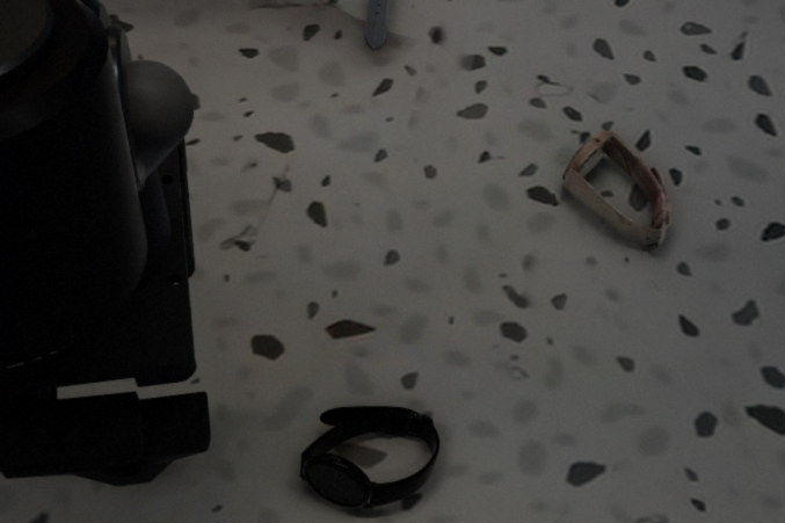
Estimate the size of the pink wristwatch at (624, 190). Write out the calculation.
Real size: about 6.7 cm
Opposite edges: (578, 150), (668, 228)
Size in pixels = sqrt((668 - 578)^2 + (228 - 150)^2) = 119 px
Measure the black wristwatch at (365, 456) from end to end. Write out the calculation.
Real size: about 6.7 cm
Opposite edges: (300, 456), (437, 456)
Size in pixels = 437 - 300 = 137 px
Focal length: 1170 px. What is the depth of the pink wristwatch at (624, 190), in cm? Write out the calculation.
Distance = focal length * real size / size in pixels = 1170 * 6.7 / 119 = 65.9 cm
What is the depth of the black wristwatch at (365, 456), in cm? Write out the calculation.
Distance = focal length * real size / size in pixels = 1170 * 6.7 / 137 = 57.2 cm
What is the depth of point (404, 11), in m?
0.764
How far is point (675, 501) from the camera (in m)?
0.594
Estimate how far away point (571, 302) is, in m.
0.654
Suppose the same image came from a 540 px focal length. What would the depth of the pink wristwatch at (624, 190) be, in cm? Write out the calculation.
Distance = focal length * real size / size in pixels = 540 * 6.7 / 119 = 30.4 cm
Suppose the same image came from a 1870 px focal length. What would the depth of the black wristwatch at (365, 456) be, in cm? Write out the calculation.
Distance = focal length * real size / size in pixels = 1870 * 6.7 / 137 = 91.5 cm
